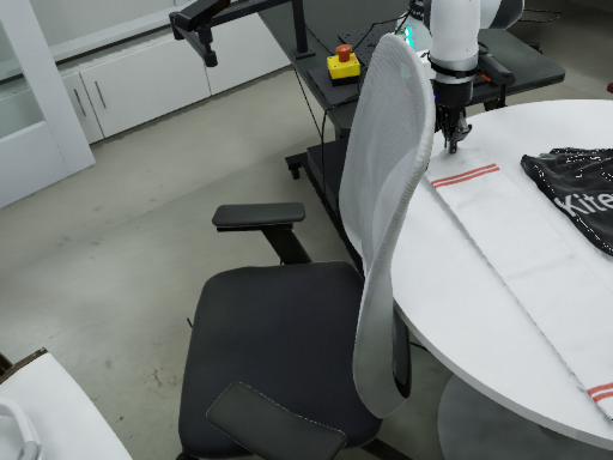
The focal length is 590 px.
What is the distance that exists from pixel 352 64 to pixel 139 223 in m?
1.31

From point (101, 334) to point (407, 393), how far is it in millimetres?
1253

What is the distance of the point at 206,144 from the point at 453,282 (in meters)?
2.04

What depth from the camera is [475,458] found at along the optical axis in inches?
59.77

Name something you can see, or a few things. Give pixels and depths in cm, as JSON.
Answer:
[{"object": "stop button", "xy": [347, 70], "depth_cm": 148.7}, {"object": "office chair", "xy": [271, 353], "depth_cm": 127.6}]

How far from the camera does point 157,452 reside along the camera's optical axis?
64.64 inches

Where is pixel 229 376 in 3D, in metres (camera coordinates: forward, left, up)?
(1.247, 0.165, -0.313)

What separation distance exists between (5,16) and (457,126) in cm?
193.4

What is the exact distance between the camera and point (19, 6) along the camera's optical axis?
2283 mm

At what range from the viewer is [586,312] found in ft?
3.04

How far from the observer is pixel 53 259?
2315 millimetres

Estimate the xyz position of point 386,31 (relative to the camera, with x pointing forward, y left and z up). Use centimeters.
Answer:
(172.6, -23.5, 58.5)

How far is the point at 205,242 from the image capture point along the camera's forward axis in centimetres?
229.5

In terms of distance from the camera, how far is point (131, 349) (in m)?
1.93

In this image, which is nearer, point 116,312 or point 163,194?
point 116,312

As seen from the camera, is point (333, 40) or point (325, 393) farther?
point (333, 40)

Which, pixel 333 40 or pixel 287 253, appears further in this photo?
pixel 333 40

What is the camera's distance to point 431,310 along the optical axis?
969 mm
